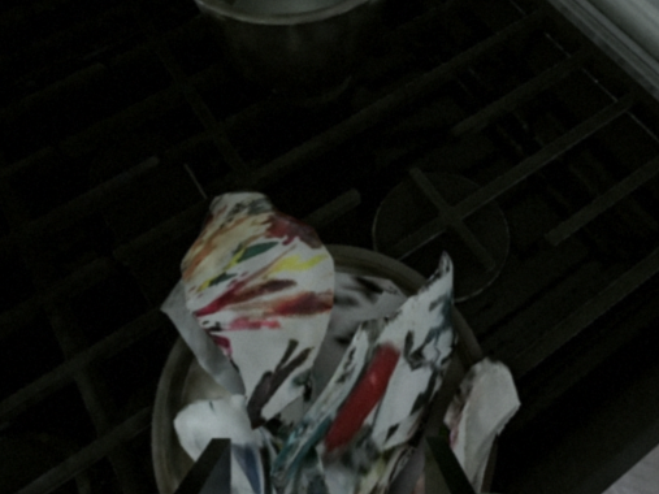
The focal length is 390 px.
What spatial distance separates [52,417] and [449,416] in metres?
0.285

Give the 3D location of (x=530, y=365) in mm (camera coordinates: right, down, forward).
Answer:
(123, 72, 232)

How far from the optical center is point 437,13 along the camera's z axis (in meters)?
0.319

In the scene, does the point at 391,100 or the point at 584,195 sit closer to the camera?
the point at 391,100

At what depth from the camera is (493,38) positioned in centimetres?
30.9

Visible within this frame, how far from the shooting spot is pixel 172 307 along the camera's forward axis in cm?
23.7

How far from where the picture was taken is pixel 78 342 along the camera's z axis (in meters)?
0.252

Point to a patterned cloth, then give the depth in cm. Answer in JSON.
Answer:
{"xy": [389, 376], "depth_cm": 16.3}

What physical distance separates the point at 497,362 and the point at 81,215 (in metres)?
0.294

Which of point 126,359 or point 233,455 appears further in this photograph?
point 126,359

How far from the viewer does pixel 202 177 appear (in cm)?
35.6

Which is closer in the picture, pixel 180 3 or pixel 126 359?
pixel 126 359

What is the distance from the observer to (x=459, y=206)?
0.873ft

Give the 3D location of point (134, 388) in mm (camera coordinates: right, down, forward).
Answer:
(-147, 107, 302)

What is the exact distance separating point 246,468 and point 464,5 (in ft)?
1.223

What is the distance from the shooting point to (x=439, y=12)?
320mm

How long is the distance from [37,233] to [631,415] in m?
0.395

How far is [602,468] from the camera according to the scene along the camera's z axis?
8.44 inches
